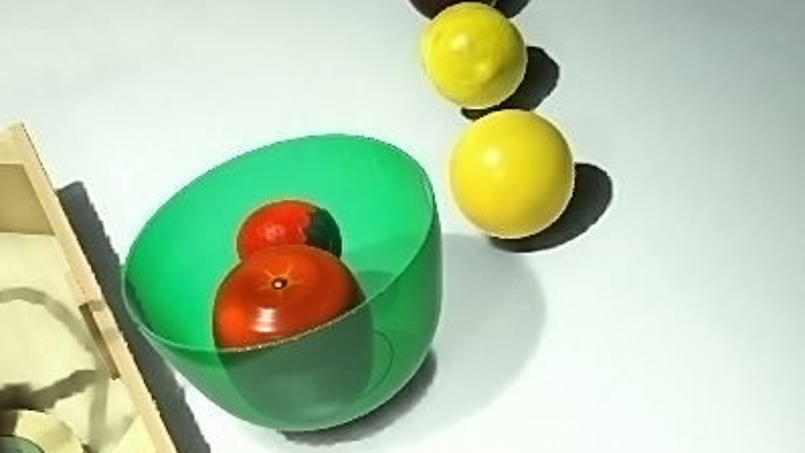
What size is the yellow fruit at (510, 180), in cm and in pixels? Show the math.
True span ≈ 6.0 cm
Edges: (510, 109), (510, 238)
Apparent span = 238 - 109 = 129 px
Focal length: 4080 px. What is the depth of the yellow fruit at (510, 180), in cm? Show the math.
Distance = focal length × true span / apparent span = 4080 × 6.0 / 129 = 189.8 cm
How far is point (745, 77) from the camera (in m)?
1.957
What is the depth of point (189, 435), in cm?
189.6
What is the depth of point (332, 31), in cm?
210.0
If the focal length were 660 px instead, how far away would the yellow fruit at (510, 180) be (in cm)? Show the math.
Distance = focal length × true span / apparent span = 660 × 6.0 / 129 = 30.7 cm
